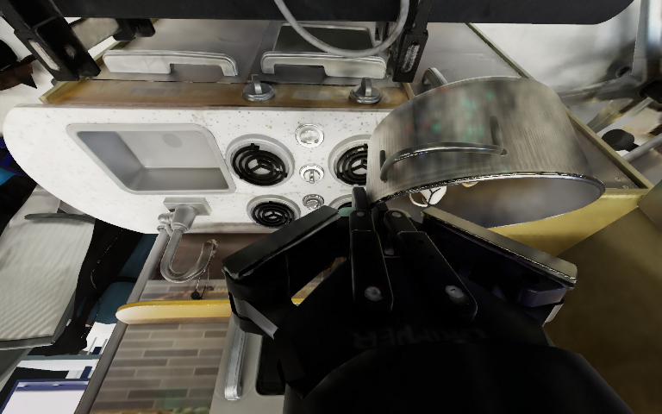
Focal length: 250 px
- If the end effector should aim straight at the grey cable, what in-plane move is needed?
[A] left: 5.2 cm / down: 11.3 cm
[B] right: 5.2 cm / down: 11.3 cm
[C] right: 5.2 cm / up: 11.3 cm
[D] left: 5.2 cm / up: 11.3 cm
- [D]
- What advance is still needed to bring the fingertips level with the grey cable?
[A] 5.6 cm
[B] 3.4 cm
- [A]
